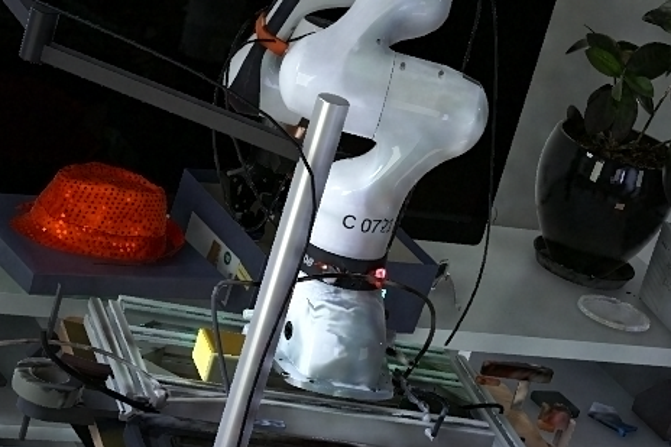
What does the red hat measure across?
22 cm or so.

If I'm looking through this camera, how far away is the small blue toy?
Around 399 cm.

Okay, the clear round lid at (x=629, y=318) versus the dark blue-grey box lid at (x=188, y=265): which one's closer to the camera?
The dark blue-grey box lid is closest.

